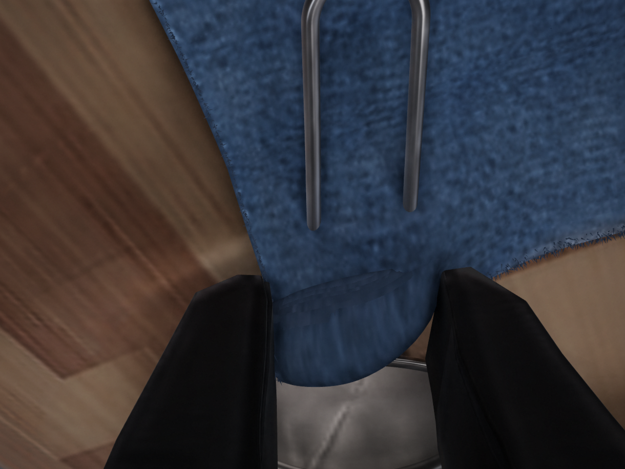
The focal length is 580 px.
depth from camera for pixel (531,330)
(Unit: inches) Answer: 3.2 inches.
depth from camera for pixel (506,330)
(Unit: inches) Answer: 3.2 inches.
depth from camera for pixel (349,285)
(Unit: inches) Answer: 3.8 inches.
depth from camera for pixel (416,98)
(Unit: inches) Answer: 3.3 inches.
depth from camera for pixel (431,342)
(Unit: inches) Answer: 3.9 inches.
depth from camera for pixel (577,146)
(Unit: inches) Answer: 4.0 inches.
